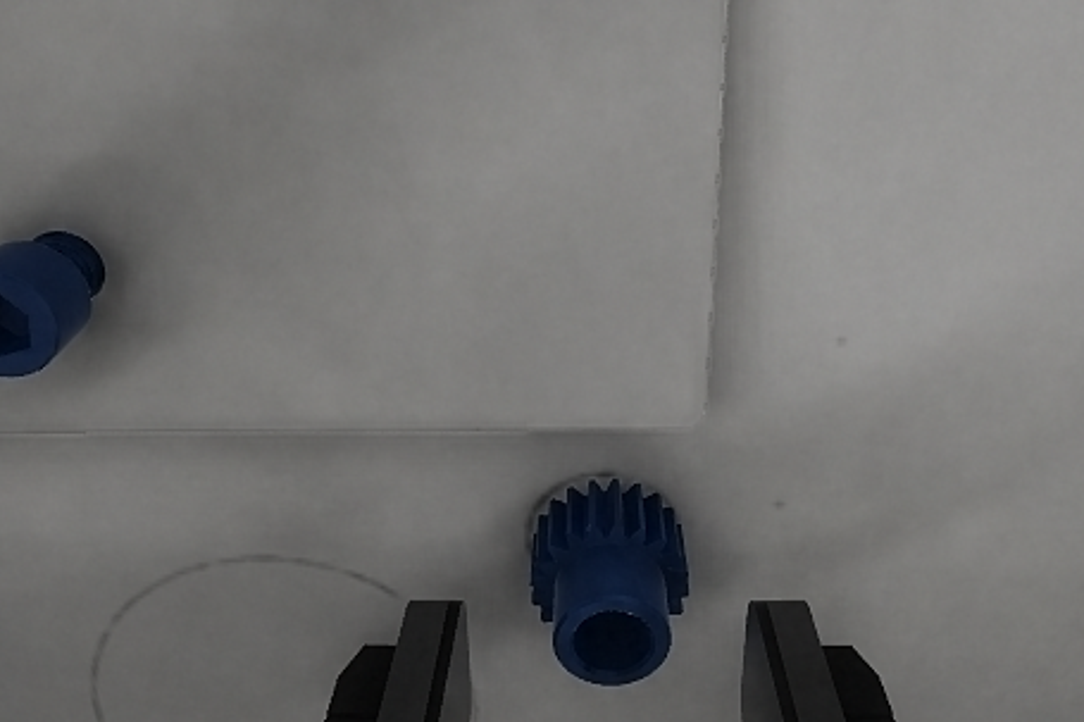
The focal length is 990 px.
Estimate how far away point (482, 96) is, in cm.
10.8
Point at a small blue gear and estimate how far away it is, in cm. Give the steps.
Pixel: (618, 620)
Edge pixels: (608, 486), (608, 685)
Size in pixels = 685 - 486 = 199 px
Actual size ~ 2.6 cm
Depth = focal length * actual size / size in pixels = 990 * 2.6 / 199 = 12.9 cm
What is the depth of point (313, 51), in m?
0.106
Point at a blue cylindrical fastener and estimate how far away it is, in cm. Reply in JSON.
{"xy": [22, 332], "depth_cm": 10.7}
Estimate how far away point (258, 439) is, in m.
0.141
